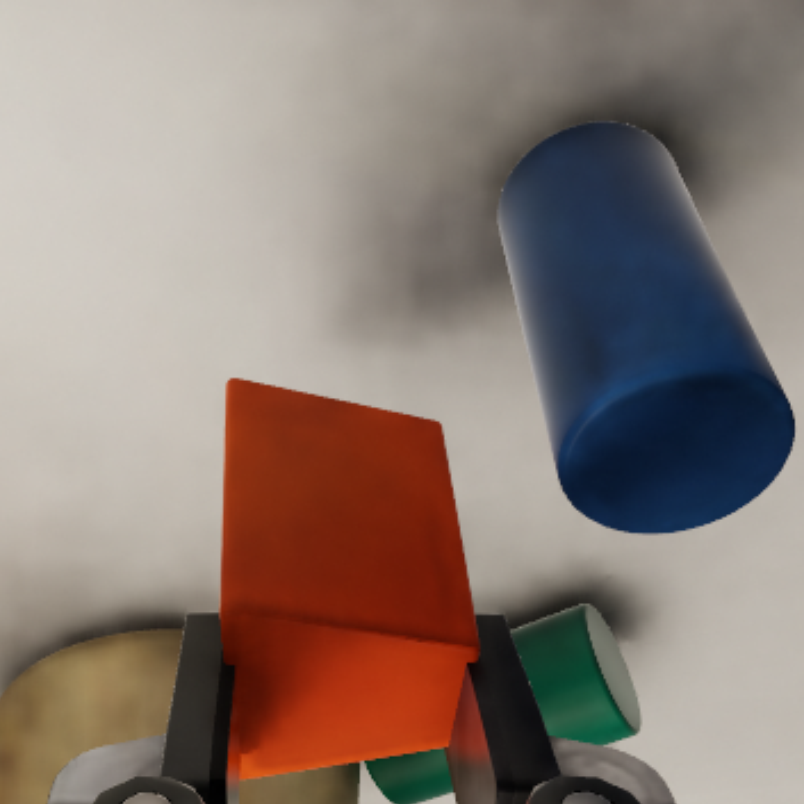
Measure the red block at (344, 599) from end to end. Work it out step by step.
True size: about 5.1 cm
Opposite edges: (316, 394), (366, 760)
Size in the image = sqrt((366 - 316)^2 + (760 - 394)^2) = 369 px
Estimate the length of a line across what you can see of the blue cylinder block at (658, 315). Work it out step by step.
True size: about 2.8 cm
Opposite edges: (533, 376), (728, 282)
Size in the image = sqrt((728 - 533)^2 + (376 - 282)^2) = 216 px
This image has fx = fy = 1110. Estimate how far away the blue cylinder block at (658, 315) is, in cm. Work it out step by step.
Distance = focal length * true size / size in the image = 1110 * 2.8 / 216 = 14.4 cm
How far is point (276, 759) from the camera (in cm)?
15.3
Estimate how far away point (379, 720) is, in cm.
14.6
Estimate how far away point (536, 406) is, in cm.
21.5
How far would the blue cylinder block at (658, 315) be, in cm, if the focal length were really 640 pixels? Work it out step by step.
Distance = focal length * true size / size in the image = 640 * 2.8 / 216 = 8.3 cm
